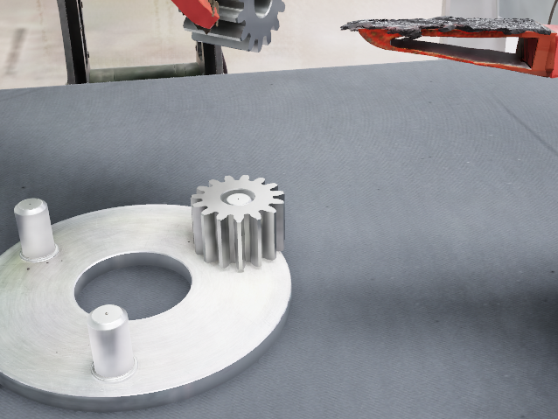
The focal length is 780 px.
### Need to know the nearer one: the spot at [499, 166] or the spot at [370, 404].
The spot at [370, 404].

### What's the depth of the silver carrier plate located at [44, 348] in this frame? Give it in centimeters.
30.2 cm.

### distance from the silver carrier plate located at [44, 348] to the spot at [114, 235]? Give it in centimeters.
8.2 cm.

